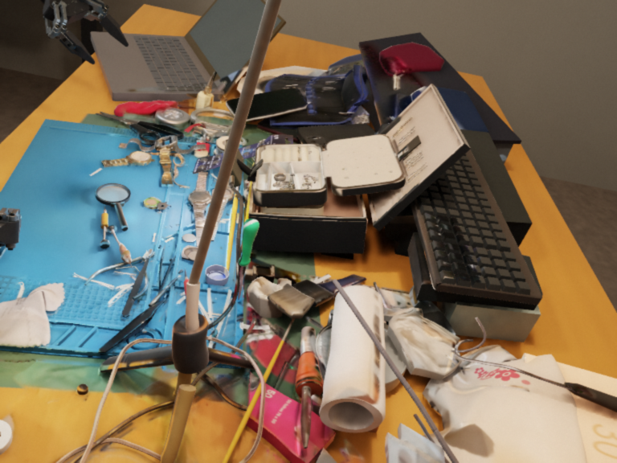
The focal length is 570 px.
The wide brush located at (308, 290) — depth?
about 29.5 in
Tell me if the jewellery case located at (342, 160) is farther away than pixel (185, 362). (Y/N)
Y
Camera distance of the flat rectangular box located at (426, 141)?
about 32.6 in
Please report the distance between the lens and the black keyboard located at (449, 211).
about 31.1 in
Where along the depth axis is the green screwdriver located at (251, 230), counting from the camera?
about 25.3 in
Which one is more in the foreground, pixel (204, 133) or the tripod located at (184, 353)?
the tripod located at (184, 353)
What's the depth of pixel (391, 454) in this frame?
about 17.7 in
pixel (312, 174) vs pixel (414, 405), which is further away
pixel (312, 174)
